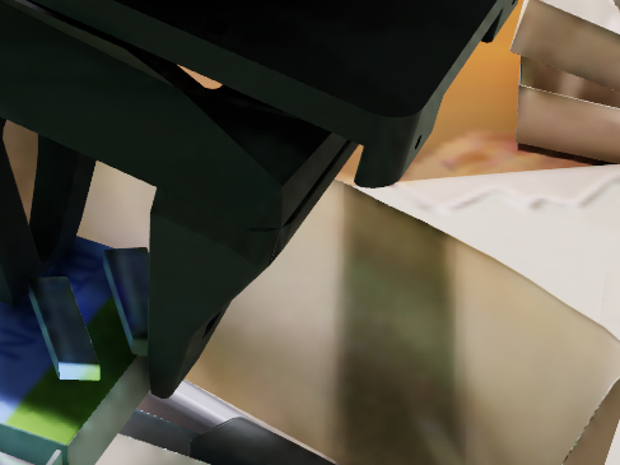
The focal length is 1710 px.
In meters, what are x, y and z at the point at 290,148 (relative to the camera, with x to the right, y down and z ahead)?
(-0.003, -0.012, 0.251)

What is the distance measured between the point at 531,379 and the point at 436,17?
12.9cm

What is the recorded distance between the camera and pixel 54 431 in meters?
0.292

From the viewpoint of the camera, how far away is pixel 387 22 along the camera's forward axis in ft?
0.816

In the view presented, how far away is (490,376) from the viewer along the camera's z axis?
368mm

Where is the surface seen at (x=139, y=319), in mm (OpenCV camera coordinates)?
(-31, 16, 310)

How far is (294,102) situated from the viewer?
236mm

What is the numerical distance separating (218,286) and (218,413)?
12.9 cm

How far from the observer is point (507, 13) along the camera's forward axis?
27.6cm

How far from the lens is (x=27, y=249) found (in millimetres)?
311

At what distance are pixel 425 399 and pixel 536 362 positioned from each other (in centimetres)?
3.3

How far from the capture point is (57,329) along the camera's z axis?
0.307 meters

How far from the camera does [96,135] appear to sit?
0.834ft

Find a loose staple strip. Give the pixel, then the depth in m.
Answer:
[60, 344], 0.303 m
